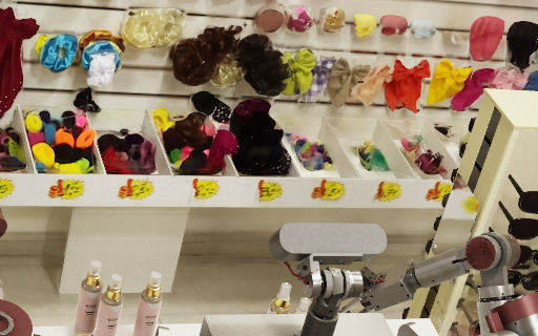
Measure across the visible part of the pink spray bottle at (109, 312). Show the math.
True span ≈ 4.2 cm
Endpoints: (98, 310), (120, 314)
Span in the image = sqrt((120 - 98)^2 + (314 - 310)^2) = 22 px
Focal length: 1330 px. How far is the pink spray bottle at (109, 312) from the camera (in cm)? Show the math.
Distance from the camera = focal length * true span / span in the image = 1330 * 4.2 / 22 = 253.9 cm
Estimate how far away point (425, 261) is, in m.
2.414
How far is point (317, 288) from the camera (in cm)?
175.4
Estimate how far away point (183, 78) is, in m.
4.223
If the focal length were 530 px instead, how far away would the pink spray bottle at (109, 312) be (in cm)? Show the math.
Distance from the camera = focal length * true span / span in the image = 530 * 4.2 / 22 = 101.2 cm
